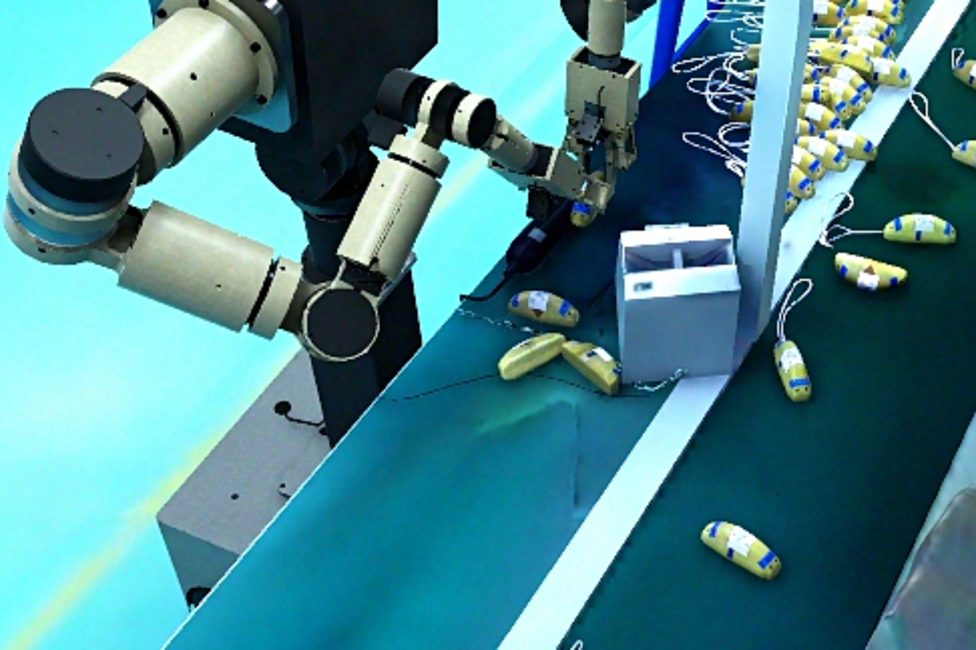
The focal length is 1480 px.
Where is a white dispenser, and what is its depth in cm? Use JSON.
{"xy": [669, 279], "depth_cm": 170.0}
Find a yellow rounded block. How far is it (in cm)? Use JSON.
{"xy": [715, 538], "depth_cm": 158.3}
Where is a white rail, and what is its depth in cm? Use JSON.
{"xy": [589, 554], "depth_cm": 158.7}
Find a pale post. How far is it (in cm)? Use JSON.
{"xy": [788, 39], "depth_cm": 153.2}
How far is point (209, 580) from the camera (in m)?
2.310
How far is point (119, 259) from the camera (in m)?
1.506
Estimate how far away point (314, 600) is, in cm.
155.6
